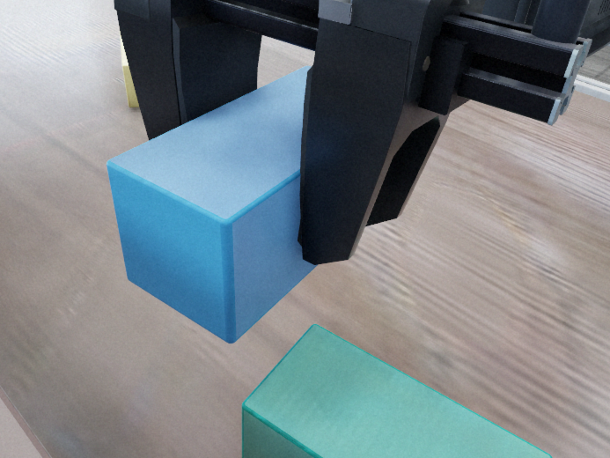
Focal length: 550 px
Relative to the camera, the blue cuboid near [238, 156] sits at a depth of 0.10 meters.
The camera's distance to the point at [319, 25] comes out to 0.08 meters.
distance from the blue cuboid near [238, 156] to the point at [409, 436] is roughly 0.07 meters
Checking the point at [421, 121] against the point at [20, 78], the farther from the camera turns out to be the point at [20, 78].
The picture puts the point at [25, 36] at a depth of 0.42 meters.
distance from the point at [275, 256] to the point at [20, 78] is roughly 0.34 meters
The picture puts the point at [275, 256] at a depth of 0.10 meters.
